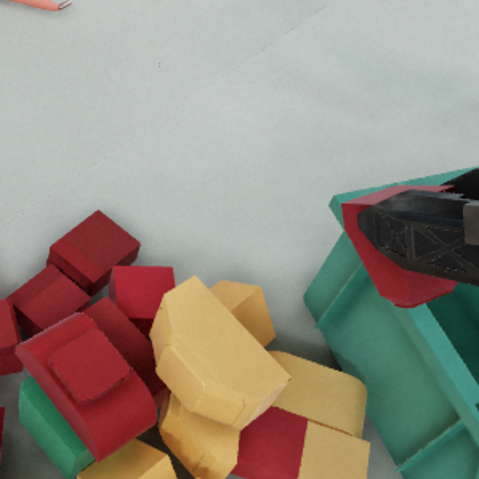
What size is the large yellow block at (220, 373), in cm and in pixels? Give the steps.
Real size: about 6.4 cm
Endpoints: (158, 307), (260, 414)
Size in the image = sqrt((260 - 158)^2 + (414 - 307)^2) = 148 px
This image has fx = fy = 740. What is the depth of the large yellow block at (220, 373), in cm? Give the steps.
Depth = focal length * real size / size in the image = 740 * 6.4 / 148 = 32.0 cm
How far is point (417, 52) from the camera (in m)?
0.573
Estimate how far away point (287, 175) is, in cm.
47.3
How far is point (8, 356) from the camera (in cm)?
34.5
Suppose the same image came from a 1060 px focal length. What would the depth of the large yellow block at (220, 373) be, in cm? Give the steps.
Depth = focal length * real size / size in the image = 1060 * 6.4 / 148 = 45.8 cm
